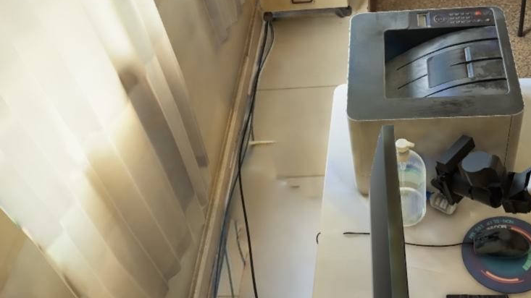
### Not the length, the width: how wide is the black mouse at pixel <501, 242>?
roughly 63 millimeters

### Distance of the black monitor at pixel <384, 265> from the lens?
roughly 867 millimeters

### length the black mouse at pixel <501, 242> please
roughly 129 millimeters

